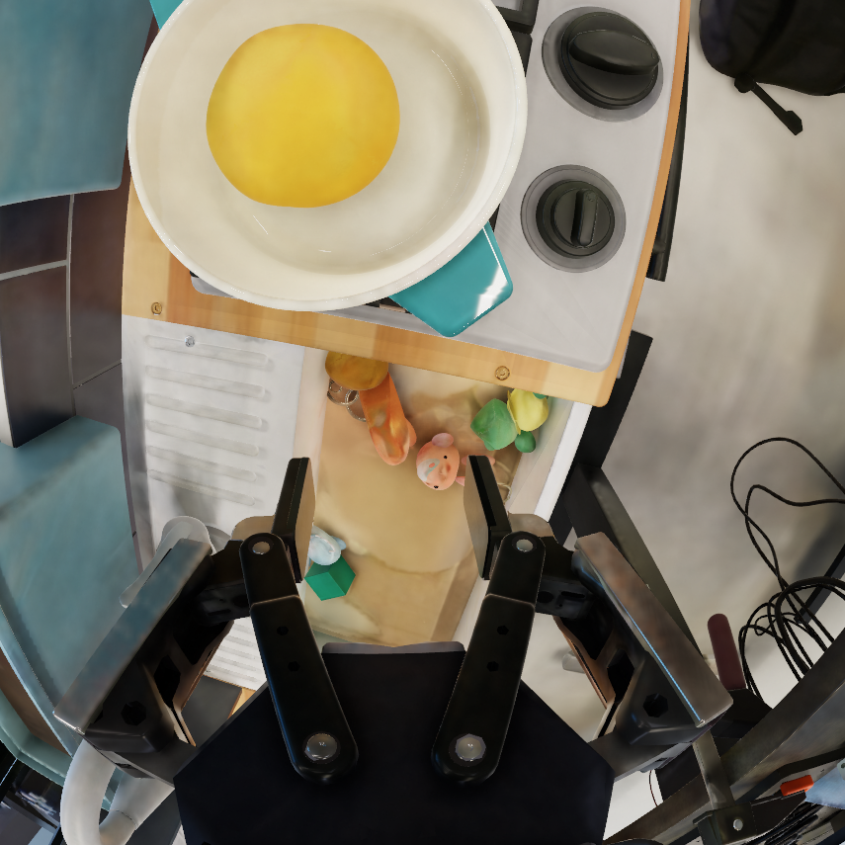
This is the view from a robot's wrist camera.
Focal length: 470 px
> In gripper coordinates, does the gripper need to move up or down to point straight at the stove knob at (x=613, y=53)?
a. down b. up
b
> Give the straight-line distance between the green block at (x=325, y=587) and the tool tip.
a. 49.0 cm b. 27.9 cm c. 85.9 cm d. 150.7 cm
b
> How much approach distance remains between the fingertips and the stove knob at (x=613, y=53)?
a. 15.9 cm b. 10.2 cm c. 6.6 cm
c
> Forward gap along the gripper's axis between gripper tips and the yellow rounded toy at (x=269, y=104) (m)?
0.006 m
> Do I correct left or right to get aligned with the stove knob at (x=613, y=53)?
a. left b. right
b
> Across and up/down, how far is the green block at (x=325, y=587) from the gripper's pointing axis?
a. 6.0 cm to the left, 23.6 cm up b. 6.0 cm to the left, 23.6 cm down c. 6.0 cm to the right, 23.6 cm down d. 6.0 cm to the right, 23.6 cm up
b
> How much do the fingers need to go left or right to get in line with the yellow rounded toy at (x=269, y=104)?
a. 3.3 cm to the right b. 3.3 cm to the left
b
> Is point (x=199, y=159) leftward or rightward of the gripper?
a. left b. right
a
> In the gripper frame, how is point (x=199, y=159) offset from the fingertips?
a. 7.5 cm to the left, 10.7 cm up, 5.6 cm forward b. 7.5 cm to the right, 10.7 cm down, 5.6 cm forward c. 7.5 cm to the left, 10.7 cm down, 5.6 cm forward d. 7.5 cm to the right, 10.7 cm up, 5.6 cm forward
a
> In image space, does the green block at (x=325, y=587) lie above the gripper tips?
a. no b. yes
a
